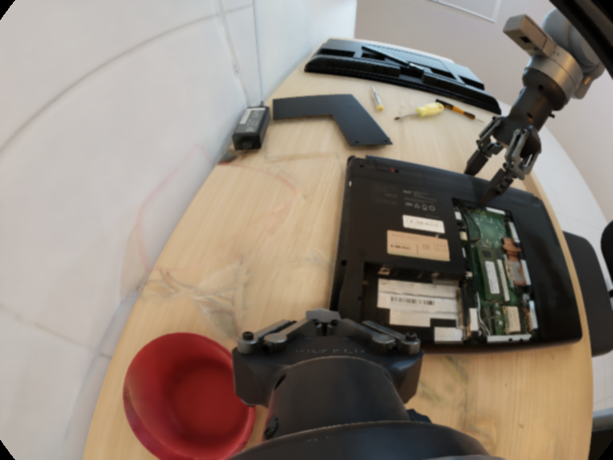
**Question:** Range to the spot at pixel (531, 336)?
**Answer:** around 17.8cm

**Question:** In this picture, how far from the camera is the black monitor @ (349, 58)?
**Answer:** around 56.6cm

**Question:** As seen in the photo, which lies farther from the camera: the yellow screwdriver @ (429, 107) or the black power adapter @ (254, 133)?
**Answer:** the yellow screwdriver

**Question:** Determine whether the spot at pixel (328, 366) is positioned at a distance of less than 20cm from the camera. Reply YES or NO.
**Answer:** YES

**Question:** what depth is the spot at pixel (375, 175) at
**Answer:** around 29.6cm

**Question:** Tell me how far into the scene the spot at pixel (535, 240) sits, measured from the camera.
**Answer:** around 24.1cm

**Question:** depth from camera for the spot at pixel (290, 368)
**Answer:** around 8.5cm

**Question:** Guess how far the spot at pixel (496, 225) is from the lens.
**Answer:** around 27.0cm

